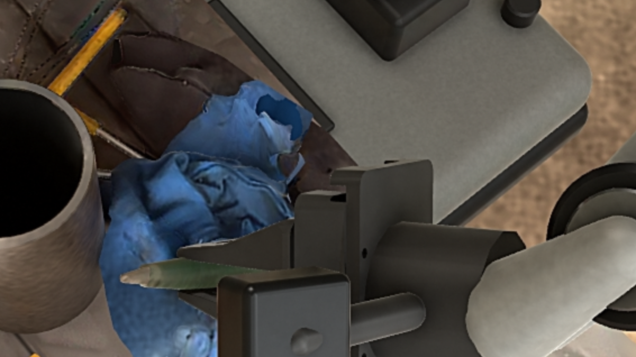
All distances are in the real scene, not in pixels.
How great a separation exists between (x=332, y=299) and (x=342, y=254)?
2.13 inches

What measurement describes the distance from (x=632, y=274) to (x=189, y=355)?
35.2cm

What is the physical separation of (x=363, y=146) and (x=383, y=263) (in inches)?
35.13

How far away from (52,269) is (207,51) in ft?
0.73

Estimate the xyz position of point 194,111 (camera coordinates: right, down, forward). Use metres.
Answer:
(-0.078, -0.042, 0.835)

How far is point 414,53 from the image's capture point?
143.8 centimetres

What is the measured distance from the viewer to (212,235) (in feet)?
2.49

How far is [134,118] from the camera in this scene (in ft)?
2.75

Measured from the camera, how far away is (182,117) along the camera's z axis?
838 millimetres

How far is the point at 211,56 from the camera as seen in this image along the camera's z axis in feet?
2.83

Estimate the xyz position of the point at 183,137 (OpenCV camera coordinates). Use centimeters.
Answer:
(-8.3, -2.5, 81.5)

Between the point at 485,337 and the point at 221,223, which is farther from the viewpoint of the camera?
the point at 221,223

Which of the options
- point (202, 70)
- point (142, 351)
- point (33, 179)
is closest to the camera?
point (142, 351)

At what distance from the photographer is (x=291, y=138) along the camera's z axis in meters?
0.83

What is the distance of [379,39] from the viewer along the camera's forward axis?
1.40 m

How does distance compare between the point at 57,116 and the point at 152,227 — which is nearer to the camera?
the point at 57,116

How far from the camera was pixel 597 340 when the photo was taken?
676 mm
